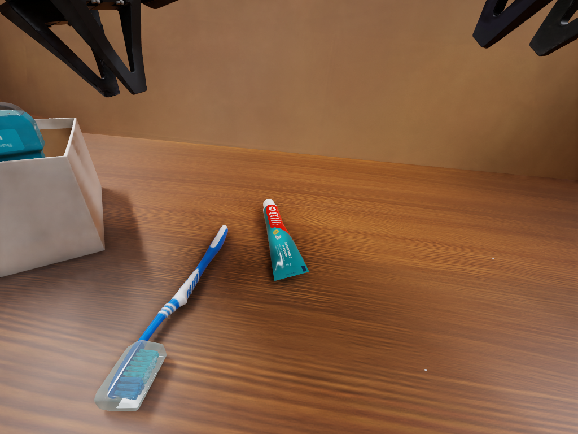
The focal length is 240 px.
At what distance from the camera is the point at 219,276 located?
0.24m

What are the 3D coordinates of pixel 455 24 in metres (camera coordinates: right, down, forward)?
(0.309, -0.357, 0.451)

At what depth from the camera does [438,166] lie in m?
0.58

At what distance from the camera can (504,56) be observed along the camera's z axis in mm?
466

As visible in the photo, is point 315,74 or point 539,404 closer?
point 539,404

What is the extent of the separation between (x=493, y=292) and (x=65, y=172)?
0.41 metres

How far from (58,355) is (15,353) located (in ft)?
0.10

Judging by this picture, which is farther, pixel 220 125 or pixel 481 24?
pixel 220 125

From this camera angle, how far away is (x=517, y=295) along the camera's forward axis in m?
0.24

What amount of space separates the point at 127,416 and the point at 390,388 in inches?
6.42

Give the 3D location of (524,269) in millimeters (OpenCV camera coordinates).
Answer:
(267, 59, 277)

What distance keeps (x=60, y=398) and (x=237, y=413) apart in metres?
0.11

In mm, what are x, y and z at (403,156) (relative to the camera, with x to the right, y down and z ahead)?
(273, -145, 580)

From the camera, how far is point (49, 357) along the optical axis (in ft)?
0.54

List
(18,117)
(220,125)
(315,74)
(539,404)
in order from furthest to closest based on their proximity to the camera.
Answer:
1. (220,125)
2. (315,74)
3. (18,117)
4. (539,404)

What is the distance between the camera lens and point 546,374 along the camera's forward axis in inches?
6.94

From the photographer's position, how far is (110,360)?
16.6 centimetres

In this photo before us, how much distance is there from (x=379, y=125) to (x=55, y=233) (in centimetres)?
57.8

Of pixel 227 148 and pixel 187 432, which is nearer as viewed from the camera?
pixel 187 432

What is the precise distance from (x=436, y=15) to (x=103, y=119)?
0.77 metres

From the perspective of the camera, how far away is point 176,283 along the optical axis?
228 mm

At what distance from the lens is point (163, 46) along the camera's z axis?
0.53 meters

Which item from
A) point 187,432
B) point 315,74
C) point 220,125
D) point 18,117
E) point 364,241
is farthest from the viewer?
point 220,125
